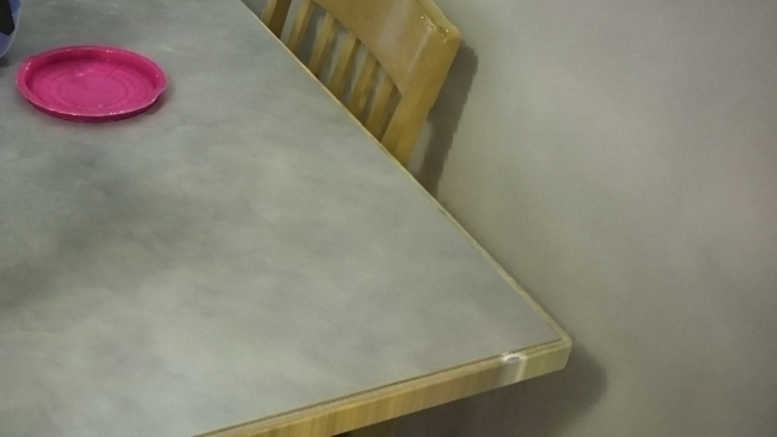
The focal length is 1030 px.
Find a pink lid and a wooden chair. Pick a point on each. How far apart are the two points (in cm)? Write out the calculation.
Pink lid: at (83, 94), depth ≈ 122.6 cm
Wooden chair: at (408, 26), depth ≈ 124.3 cm
Gap in the image plane ≈ 39.9 cm
Depth gap = 124.3 - 122.6 = 1.7 cm
Total distance = sqrt(gap in the image plane^2 + depth gap^2) = sqrt(39.9^2 + 1.7^2) = 39.9 cm
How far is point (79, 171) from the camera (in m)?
1.087
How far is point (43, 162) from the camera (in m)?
1.094
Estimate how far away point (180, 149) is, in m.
1.147
